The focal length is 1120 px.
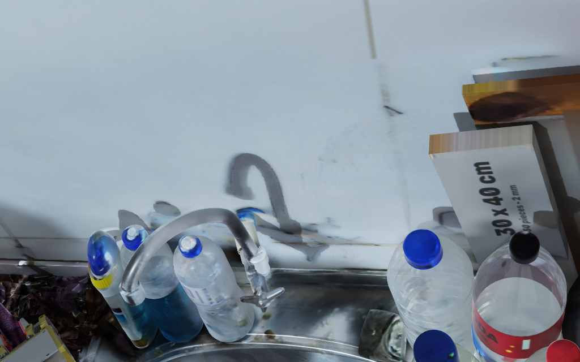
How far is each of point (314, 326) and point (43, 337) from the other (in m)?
0.364

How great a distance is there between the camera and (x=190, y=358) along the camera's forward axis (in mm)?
1516

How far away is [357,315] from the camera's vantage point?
1482mm

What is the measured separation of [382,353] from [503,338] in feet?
0.844

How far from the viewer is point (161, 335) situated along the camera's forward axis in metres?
1.509

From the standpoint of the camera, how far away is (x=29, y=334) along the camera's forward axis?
136.3 cm

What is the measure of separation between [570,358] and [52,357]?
57.1 cm

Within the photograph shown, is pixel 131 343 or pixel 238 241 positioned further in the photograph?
pixel 131 343

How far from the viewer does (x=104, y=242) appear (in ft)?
4.363

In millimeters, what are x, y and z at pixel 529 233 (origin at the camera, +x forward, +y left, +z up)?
(1125, -241, -53)

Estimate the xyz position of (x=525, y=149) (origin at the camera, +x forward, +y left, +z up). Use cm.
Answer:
(107.3, -22.6, 3.0)

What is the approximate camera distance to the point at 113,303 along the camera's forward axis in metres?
1.391

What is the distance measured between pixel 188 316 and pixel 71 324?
171 millimetres

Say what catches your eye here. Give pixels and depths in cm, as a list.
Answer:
- clear bottle [196,257]: 131.8 cm
- chrome tap spout [144,251]: 108.3 cm

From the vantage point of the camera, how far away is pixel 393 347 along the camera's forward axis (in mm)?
1432

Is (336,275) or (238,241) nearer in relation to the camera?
(238,241)

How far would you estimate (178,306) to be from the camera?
1.414 metres

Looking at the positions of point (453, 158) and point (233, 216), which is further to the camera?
point (233, 216)
